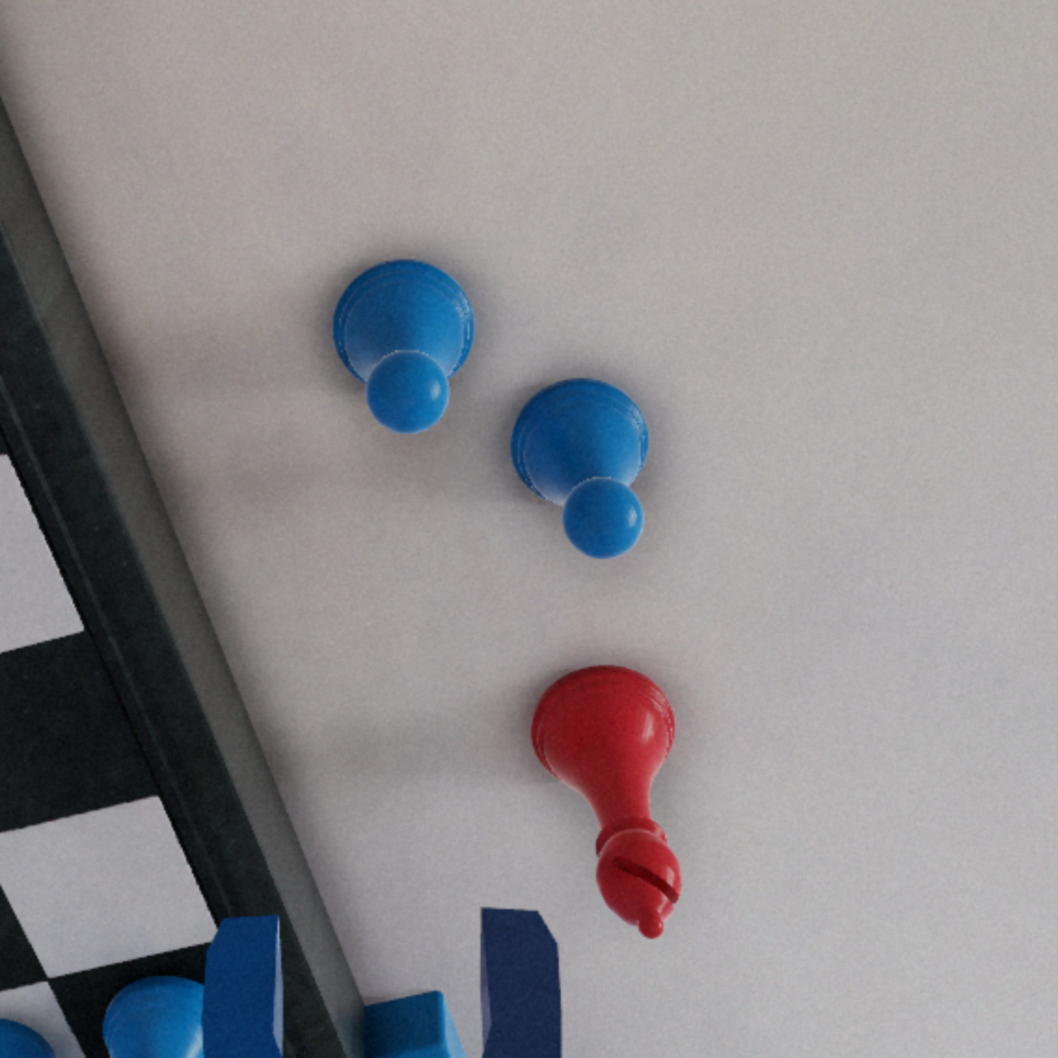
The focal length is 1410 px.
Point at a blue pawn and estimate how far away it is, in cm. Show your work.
Pixel: (582, 420)
Endpoints: (514, 468), (642, 468)
Size in pixels = 642 − 514 = 128 px
Physical size ≈ 1.4 cm
Distance = focal length × physical size / size in pixels = 1410 × 1.4 / 128 = 15.4 cm
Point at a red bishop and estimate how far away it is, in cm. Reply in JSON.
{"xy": [624, 716], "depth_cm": 16.2}
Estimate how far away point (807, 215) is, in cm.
14.5
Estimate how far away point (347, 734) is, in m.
0.17
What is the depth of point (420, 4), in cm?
13.8
